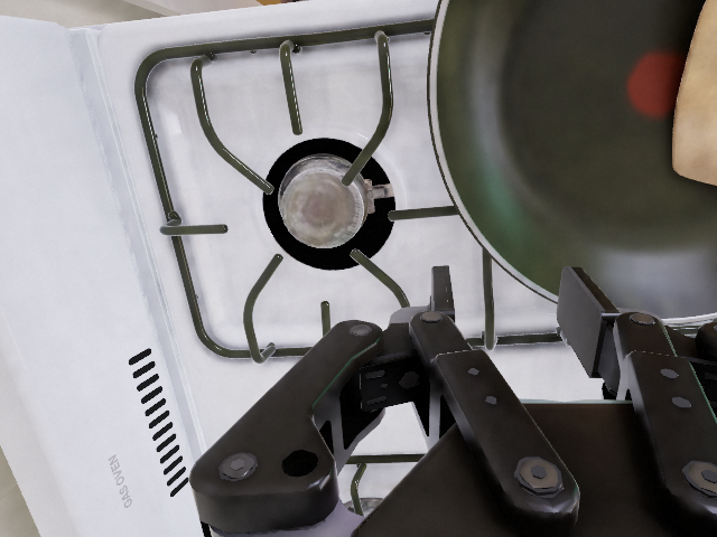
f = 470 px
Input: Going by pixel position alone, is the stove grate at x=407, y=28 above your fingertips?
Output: yes
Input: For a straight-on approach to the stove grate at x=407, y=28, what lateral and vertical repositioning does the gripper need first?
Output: 0.039m to the left; 0.096m up
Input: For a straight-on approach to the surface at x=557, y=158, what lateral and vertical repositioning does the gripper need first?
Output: 0.053m to the right; 0.023m up
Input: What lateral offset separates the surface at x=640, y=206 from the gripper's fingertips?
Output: 0.108m to the right
